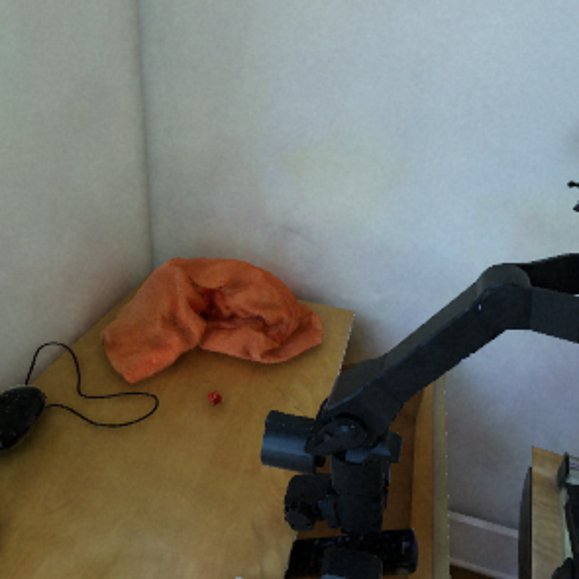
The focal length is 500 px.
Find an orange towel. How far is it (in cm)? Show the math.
Position in the image: (193, 315)
Edge pixels: (106, 326), (295, 301)
Size in pixels = √((295 − 106)² + (326 − 301)²) = 191 px
True size ≈ 36.0 cm
Depth = focal length × true size ÷ size in pixels = 500 × 36.0 ÷ 191 = 94.2 cm
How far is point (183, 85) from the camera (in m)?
1.01
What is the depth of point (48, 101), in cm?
77.7
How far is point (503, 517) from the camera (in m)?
1.30
